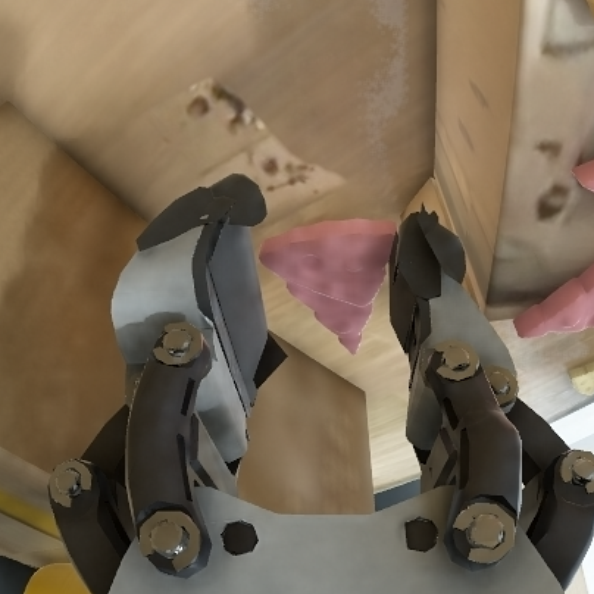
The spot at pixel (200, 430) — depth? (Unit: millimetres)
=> Somewhere near 77 millimetres.
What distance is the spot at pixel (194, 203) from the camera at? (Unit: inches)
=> The depth is 3.7 inches.
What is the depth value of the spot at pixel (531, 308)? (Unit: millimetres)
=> The camera is 132 millimetres from the spot at pixel (531, 308).
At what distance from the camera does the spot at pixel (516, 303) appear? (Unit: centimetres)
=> The spot at pixel (516, 303) sits about 13.2 centimetres away.
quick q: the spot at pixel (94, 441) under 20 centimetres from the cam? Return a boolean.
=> true
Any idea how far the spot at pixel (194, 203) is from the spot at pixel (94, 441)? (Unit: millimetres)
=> They're about 52 millimetres apart.
